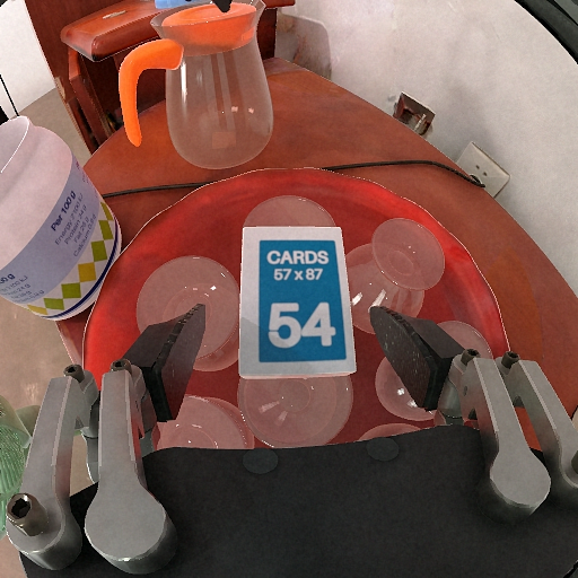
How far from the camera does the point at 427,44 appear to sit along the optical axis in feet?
0.97

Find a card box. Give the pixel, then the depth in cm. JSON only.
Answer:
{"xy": [276, 325], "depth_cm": 13.3}

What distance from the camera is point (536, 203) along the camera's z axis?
324 millimetres

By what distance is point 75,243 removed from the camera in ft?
0.60

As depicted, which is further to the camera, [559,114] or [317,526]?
[559,114]

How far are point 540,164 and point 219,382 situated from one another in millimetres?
496

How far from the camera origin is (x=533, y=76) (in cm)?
20.9

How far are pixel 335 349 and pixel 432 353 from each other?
2.25 inches

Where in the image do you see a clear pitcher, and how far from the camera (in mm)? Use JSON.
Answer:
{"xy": [211, 105], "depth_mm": 227}

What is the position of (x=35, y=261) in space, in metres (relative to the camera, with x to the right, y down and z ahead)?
(-0.182, -0.020, 0.153)

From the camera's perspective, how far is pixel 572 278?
0.32 meters

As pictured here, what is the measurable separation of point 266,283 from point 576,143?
1.456ft

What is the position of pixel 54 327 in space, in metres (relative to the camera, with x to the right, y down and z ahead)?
(-0.927, 0.154, 0.885)

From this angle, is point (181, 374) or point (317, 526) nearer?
point (317, 526)

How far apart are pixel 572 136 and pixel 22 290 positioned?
62.1 centimetres

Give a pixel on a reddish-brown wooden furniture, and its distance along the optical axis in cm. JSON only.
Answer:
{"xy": [76, 79], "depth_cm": 25.1}

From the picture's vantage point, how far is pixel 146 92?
34.2 centimetres

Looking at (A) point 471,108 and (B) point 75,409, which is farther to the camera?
(A) point 471,108

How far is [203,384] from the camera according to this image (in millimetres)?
221

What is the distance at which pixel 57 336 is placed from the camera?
0.87 metres
